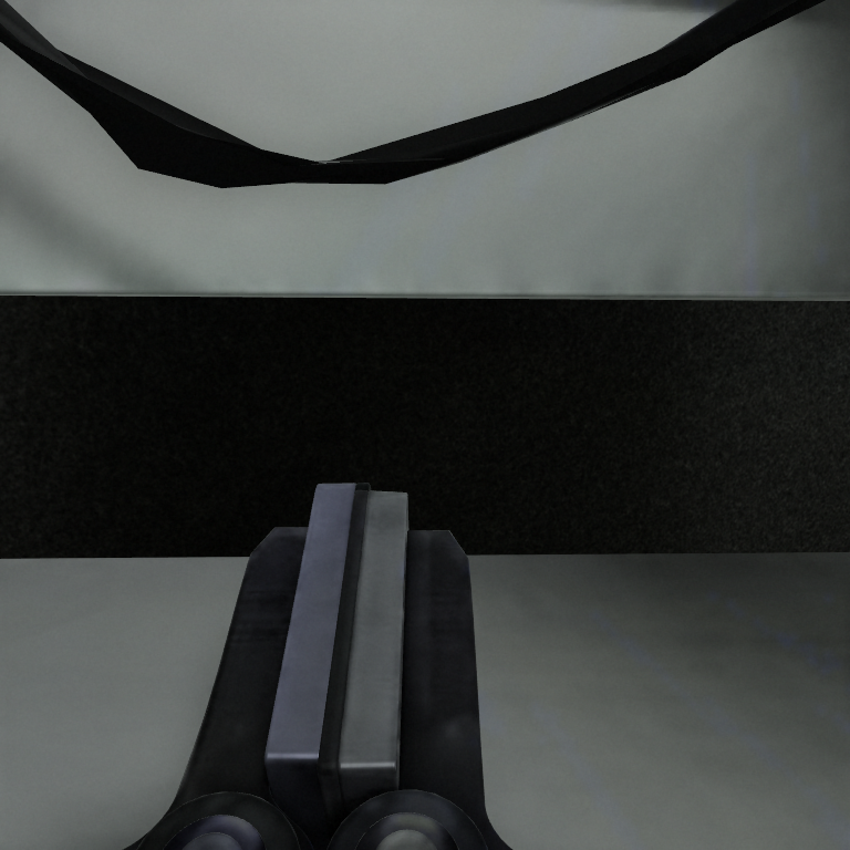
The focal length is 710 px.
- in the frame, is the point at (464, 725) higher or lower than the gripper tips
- Lower.
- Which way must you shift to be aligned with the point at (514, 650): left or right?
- Right.
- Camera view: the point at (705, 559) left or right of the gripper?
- Right.
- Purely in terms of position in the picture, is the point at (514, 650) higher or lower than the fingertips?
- Lower.
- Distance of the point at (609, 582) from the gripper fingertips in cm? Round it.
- 17 cm.
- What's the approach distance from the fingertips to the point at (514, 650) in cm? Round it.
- 5 cm.
